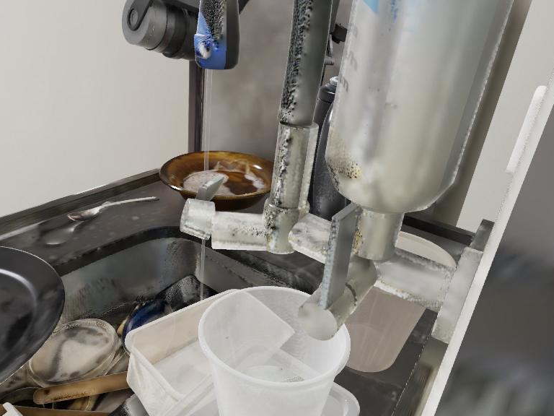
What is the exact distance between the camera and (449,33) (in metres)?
0.146

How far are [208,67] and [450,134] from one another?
0.274 m

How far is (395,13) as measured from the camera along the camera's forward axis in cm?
14.9

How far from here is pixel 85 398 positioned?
1.485ft

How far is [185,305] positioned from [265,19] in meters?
0.539

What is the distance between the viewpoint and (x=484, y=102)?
0.872 meters

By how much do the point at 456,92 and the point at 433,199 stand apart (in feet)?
0.158

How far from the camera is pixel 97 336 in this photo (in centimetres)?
52.1

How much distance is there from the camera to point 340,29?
2.120ft

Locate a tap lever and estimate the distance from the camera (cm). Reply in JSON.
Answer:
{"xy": [334, 287], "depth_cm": 17.2}

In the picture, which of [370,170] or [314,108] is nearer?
[370,170]

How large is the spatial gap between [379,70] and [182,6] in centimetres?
52.6

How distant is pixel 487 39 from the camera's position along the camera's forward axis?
0.498 feet

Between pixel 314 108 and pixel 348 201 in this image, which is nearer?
pixel 314 108

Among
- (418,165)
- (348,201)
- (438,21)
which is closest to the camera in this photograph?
(438,21)

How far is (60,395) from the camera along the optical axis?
0.435m

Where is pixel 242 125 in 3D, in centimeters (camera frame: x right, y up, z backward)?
(-7.4, 17.8, -86.9)

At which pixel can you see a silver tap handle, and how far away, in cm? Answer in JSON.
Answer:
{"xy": [192, 220], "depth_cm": 24.0}

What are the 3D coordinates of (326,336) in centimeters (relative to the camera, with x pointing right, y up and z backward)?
(2.1, -5.6, -17.8)
